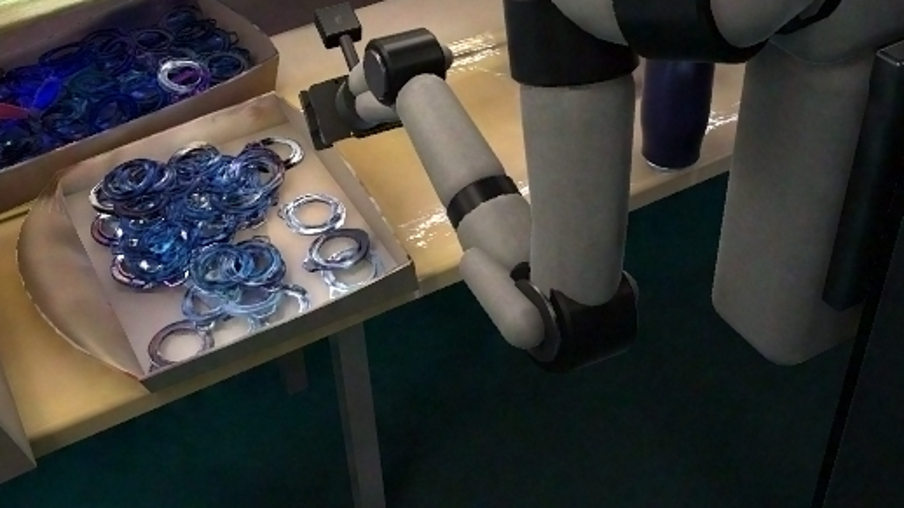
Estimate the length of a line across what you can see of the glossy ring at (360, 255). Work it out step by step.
Actual size ≈ 7.2 cm
Edge pixels: (307, 251), (369, 247)
Size in pixels = √((369 - 307)² + (251 - 247)²) = 62 px
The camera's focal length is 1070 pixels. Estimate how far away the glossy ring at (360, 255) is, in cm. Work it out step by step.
Depth = focal length · actual size / size in pixels = 1070 · 7.2 / 62 = 124.3 cm
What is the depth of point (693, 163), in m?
1.287
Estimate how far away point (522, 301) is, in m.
0.796
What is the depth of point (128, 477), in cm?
189.5
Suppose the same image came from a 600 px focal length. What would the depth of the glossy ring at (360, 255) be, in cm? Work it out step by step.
Depth = focal length · actual size / size in pixels = 600 · 7.2 / 62 = 69.7 cm
